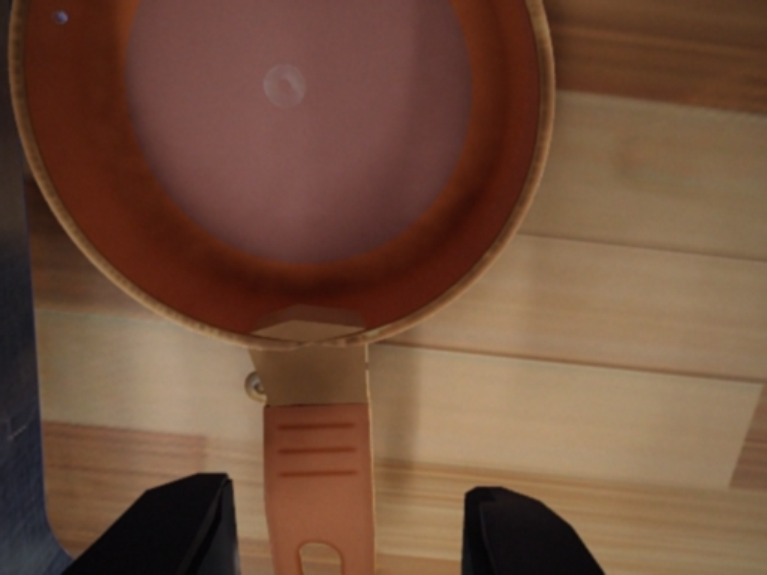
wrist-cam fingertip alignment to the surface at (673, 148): 67 millimeters to the right and 58 millimeters up
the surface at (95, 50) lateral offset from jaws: 50 millimeters to the left
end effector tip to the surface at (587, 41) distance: 103 millimeters
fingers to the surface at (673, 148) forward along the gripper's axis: 48 millimeters
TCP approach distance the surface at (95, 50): 43 millimeters
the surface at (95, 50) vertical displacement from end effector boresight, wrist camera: 77 millimeters up
